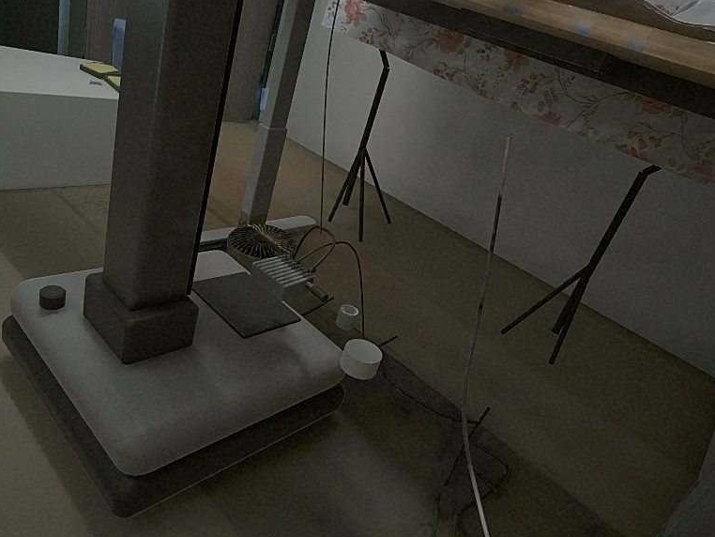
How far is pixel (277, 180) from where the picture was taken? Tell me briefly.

Roughly 236.2 cm.

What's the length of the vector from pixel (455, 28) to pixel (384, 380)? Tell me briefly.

That's roughly 83.7 cm.

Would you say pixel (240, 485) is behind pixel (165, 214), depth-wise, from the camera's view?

yes

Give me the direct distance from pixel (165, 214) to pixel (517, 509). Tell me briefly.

They're about 88.7 cm apart.

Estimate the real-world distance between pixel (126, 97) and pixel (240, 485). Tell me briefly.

Around 66.4 cm, point to point.

